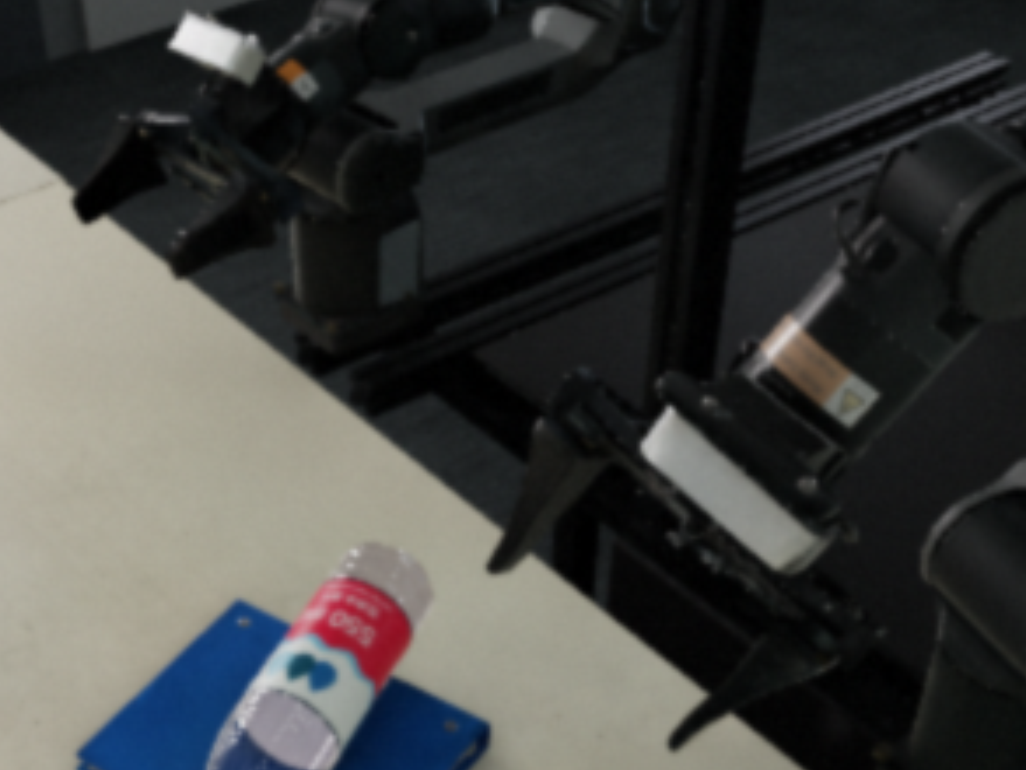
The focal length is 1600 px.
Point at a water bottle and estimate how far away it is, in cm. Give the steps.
Position in the image: (309, 708)
Edge pixels: (268, 661), (360, 722)
Size in pixels = √((360 − 268)² + (722 − 661)²) = 110 px
True size ≈ 6.1 cm
Distance = focal length × true size / size in pixels = 1600 × 6.1 / 110 = 88.7 cm
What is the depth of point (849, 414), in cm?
60.5
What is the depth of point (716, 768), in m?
0.905
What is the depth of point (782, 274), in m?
1.307
